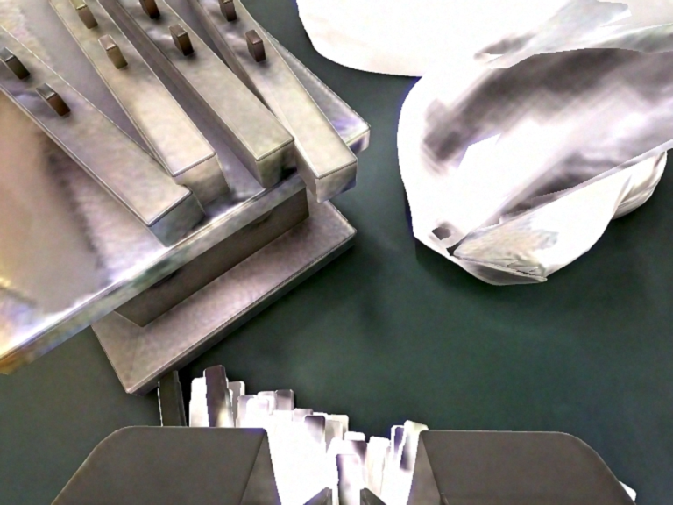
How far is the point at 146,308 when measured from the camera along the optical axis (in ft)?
0.668

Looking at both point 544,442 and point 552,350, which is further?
point 552,350

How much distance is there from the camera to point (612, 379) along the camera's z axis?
0.219 meters

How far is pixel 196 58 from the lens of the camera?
15.0cm

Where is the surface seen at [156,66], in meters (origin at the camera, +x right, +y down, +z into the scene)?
(-0.079, -0.082, 0.174)

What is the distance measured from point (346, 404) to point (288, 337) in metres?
0.049

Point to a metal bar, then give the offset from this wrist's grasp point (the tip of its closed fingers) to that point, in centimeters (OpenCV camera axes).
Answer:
[115, 171], offset (-7.5, -11.5, -1.2)

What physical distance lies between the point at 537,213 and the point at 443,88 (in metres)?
0.072

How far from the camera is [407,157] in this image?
20.8 cm

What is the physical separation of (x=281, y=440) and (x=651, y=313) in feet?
0.738

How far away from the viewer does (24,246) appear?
0.445 ft

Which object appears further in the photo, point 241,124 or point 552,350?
point 552,350

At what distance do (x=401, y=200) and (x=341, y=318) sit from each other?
9.3cm

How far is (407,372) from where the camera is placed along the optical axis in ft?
0.727

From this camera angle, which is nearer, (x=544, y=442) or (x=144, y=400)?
(x=544, y=442)

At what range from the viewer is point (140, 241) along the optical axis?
0.136 metres

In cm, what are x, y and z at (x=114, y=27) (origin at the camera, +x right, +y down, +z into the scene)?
(-8.6, -8.7, 15.3)

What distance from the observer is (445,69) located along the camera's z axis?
0.182 meters
